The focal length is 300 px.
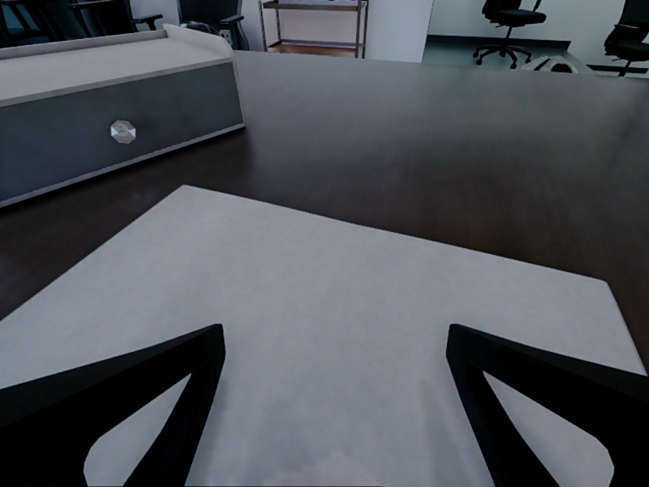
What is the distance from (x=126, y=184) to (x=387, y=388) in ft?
0.828

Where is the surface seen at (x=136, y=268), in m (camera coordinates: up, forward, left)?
(-0.015, 0.177, 0.110)

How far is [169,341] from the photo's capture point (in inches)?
3.24

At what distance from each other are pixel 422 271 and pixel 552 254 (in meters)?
0.089

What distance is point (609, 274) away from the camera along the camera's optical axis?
178mm

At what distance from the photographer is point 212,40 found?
29.3 centimetres

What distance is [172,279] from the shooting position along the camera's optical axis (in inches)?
6.73

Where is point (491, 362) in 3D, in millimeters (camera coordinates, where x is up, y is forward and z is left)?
(-33, 83, -46)

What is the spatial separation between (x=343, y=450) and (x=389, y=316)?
6.3cm

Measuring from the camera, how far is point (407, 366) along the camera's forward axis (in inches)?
5.27

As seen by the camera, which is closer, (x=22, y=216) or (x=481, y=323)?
(x=481, y=323)

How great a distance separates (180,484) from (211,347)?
0.035 m

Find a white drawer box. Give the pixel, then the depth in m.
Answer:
[63,93], 0.215 m

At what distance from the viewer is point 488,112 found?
369mm

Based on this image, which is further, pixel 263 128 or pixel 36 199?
pixel 263 128

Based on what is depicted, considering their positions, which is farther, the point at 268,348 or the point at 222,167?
the point at 222,167

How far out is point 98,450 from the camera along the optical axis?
111 mm

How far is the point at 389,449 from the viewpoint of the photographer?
0.366 feet
